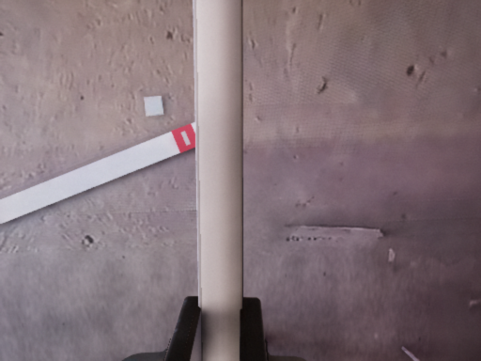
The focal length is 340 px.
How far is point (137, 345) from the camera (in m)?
1.020
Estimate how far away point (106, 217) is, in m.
0.961
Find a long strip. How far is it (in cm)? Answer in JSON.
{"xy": [136, 155], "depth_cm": 92.8}
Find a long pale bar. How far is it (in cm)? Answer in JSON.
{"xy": [216, 313], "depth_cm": 10.6}
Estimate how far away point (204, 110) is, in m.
0.098
